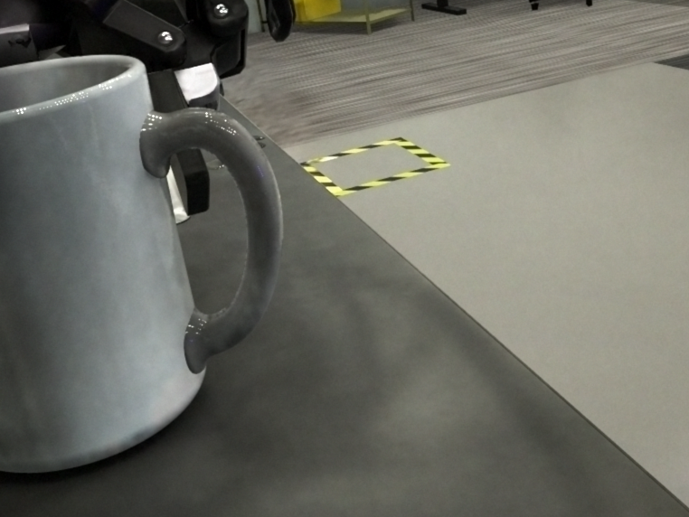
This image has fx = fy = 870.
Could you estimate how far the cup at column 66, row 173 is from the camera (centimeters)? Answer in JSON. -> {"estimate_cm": 19.0}
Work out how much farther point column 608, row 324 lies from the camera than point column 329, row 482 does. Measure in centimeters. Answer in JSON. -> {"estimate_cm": 175.5}
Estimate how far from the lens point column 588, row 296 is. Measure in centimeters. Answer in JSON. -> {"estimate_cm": 209.3}
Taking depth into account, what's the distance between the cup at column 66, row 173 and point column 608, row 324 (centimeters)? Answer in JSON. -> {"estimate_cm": 188.8}
